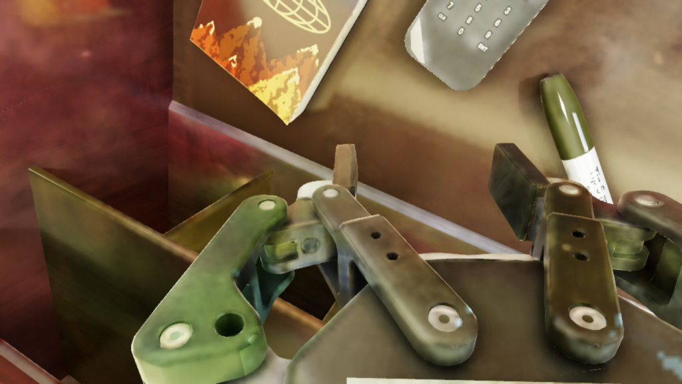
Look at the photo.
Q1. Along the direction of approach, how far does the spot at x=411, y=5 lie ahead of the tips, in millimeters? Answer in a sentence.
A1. The forward distance from the fingertips along the gripper's pointing direction to the spot at x=411, y=5 is 142 mm.

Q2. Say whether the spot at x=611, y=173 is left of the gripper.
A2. no

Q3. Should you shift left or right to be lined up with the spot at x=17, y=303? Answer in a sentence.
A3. For alignment with the spot at x=17, y=303, the direction of travel is left.

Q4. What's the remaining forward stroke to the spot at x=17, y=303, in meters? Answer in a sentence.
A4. To be level with the spot at x=17, y=303, the gripper must still advance 0.081 m.

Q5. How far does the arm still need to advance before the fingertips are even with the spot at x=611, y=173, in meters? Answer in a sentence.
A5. Along the gripper's pointing direction, the spot at x=611, y=173 lies ahead of the fingertips by 0.080 m.

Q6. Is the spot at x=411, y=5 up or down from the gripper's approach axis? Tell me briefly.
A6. Move up.

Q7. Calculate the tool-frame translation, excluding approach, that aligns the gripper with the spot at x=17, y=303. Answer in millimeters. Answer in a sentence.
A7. It's 295 mm left and 166 mm down in the gripper's frame.

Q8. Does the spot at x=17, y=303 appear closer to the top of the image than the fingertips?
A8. No.

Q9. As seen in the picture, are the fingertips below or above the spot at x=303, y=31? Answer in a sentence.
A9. The fingertips appear below the spot at x=303, y=31 in the picture.

